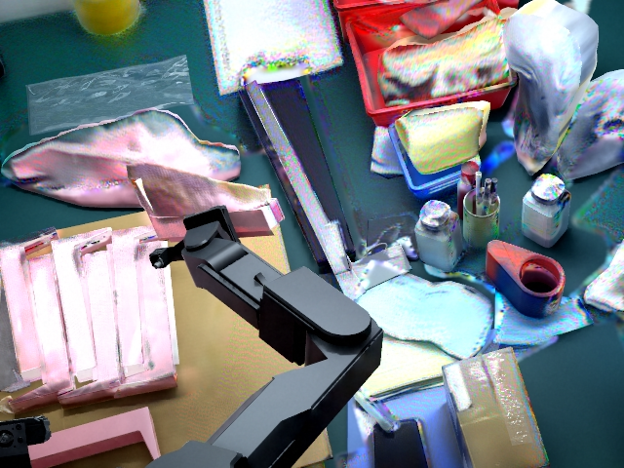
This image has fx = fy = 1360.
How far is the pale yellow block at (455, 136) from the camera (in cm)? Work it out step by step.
Real size ≈ 15.5 cm
Edges: (402, 144), (485, 133)
Size in pixels = sqrt((485 - 402)^2 + (144 - 133)^2) = 84 px
Depth = focal length * real size / size in pixels = 1360 * 15.5 / 84 = 251.0 cm
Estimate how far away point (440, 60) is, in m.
2.67
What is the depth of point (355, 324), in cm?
183.4
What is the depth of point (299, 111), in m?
2.65
